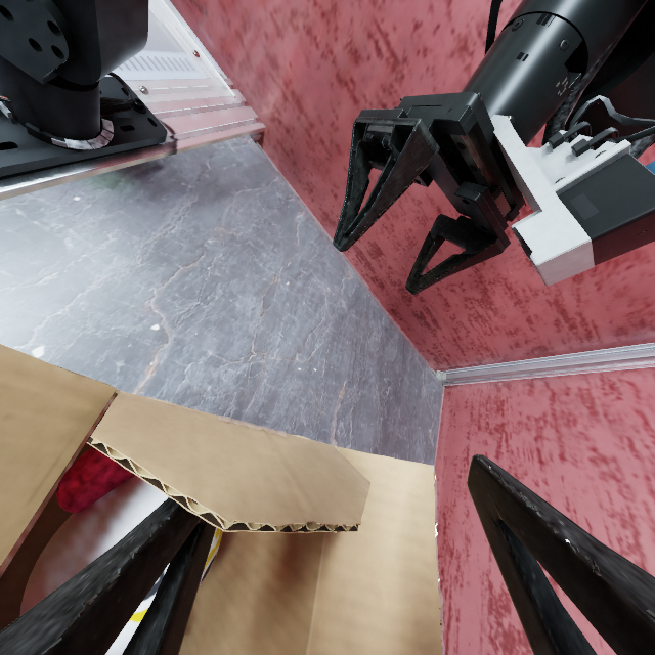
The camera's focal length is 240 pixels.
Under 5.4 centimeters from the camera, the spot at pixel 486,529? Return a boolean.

false

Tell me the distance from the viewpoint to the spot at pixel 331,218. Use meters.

Looks like 0.519 meters.

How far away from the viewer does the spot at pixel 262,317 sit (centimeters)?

Somewhere near 33.5 centimeters.

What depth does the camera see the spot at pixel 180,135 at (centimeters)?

It's 33.5 centimeters away.

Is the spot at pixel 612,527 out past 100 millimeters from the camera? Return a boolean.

true

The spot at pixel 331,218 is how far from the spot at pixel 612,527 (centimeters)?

It's about 66.9 centimeters.

